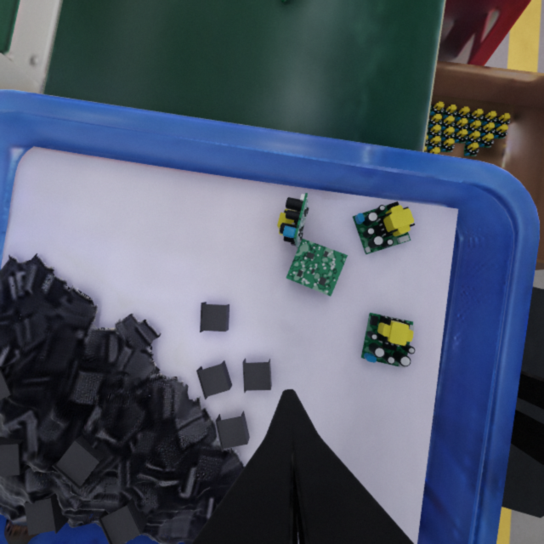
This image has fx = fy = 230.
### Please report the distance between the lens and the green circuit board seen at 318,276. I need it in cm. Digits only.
17.0

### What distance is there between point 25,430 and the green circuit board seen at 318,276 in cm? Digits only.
22.1

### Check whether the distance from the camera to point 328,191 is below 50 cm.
yes

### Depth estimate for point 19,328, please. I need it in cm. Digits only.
18.1

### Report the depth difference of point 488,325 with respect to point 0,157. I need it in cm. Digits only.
-3.3

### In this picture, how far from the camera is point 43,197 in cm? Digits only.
20.4

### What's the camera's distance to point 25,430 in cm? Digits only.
15.5

